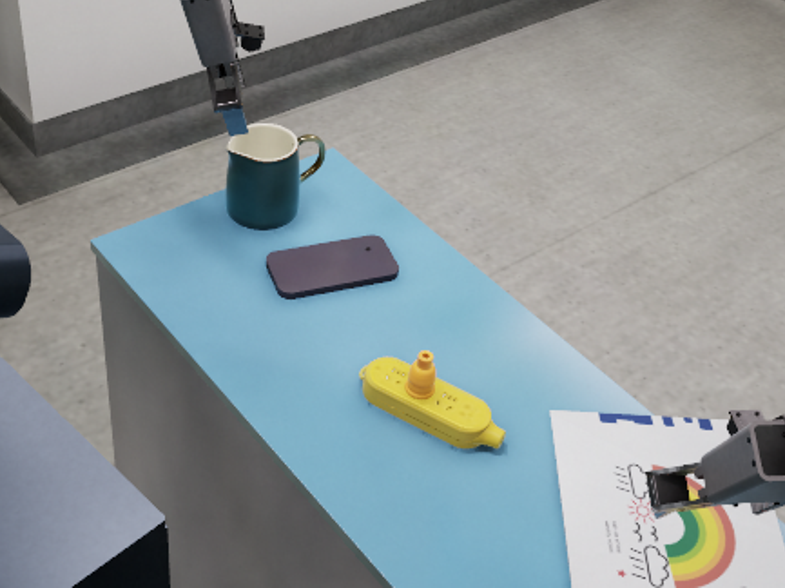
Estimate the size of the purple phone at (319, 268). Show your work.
True size ~ 16.8 cm
Opposite edges: (270, 277), (392, 256)
Size in pixels = sqrt((392 - 270)**2 + (277 - 256)**2) = 124 px
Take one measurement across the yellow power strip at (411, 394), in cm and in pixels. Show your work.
True size ~ 18.2 cm
Opposite edges: (361, 369), (503, 440)
Size in pixels = sqrt((503 - 361)**2 + (440 - 369)**2) = 159 px
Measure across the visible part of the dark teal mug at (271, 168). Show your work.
True size ~ 14.3 cm
Opposite edges: (255, 230), (282, 127)
Size in pixels = sqrt((282 - 255)**2 + (230 - 127)**2) = 106 px
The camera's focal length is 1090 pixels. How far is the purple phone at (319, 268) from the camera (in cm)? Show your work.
Distance from the camera = focal length * true size / size in pixels = 1090 * 16.8 / 124 = 147.7 cm
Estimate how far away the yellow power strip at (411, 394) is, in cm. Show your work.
Distance from the camera = focal length * true size / size in pixels = 1090 * 18.2 / 159 = 124.8 cm
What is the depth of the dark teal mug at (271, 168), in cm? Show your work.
Distance from the camera = focal length * true size / size in pixels = 1090 * 14.3 / 106 = 147.0 cm
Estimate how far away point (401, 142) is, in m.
3.155
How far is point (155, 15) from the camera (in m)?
2.935
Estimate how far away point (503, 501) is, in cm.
117.4
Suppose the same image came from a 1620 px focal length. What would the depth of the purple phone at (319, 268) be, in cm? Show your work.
Distance from the camera = focal length * true size / size in pixels = 1620 * 16.8 / 124 = 219.5 cm
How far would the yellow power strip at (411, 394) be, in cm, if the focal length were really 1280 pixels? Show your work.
Distance from the camera = focal length * true size / size in pixels = 1280 * 18.2 / 159 = 146.5 cm
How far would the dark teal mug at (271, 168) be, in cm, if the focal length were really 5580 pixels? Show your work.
Distance from the camera = focal length * true size / size in pixels = 5580 * 14.3 / 106 = 752.8 cm
